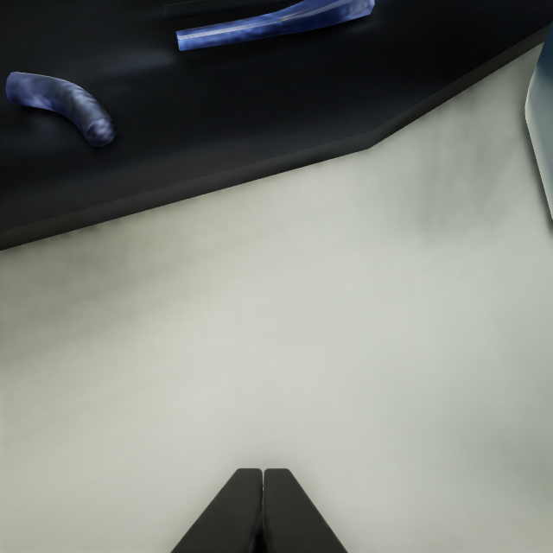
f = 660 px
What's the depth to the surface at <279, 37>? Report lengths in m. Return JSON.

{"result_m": 0.186}

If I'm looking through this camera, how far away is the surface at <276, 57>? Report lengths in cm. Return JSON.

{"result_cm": 18.1}

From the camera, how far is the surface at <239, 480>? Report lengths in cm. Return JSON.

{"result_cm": 10.0}

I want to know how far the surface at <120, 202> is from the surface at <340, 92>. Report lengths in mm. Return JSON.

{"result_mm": 65}

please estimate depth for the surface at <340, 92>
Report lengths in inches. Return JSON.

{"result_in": 6.8}

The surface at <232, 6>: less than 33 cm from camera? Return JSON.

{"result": true}

